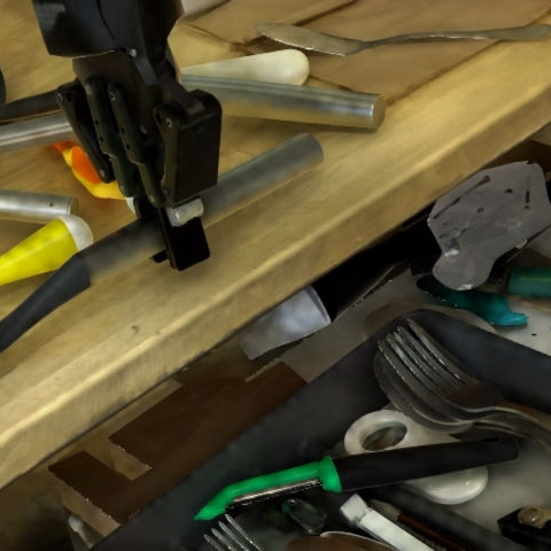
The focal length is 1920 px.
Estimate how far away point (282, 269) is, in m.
1.025
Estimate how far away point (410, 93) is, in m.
1.144
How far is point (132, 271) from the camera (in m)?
1.041
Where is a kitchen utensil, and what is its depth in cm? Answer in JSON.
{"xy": [110, 254], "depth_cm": 99.3}
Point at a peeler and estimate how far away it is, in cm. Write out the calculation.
Location: (497, 449)
Edge pixels: (212, 498), (516, 440)
Span in the image = √((516 − 212)² + (498 − 440)²) = 309 px
Actual span ≈ 18.0 cm
Distance from the camera = focal length × actual span ÷ span in the image = 1920 × 18.0 ÷ 309 = 111.8 cm
